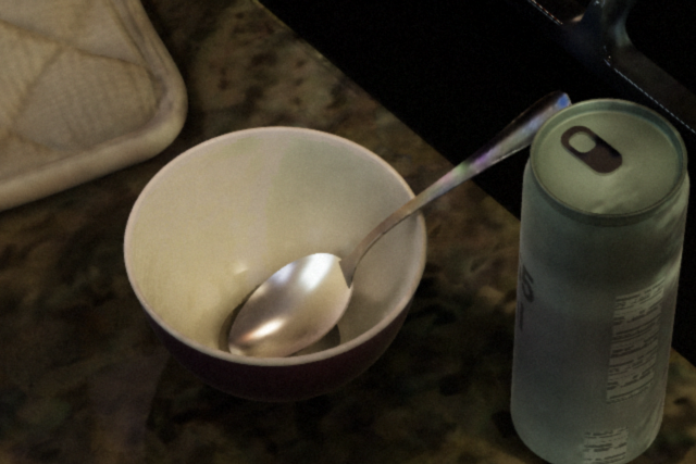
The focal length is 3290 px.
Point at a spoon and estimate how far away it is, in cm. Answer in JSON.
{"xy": [302, 284], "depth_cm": 127.3}
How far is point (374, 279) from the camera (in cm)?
127.0
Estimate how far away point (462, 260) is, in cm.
130.3
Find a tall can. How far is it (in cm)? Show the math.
Pixel: (578, 300)
Opposite edges: (517, 279), (677, 291)
Size in the image = √((677 − 517)² + (291 − 279)²) = 160 px
Real size ≈ 5.6 cm
Distance from the camera = focal length × real size ÷ size in the image = 3290 × 5.6 ÷ 160 = 115.2 cm
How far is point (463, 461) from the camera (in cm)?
124.6
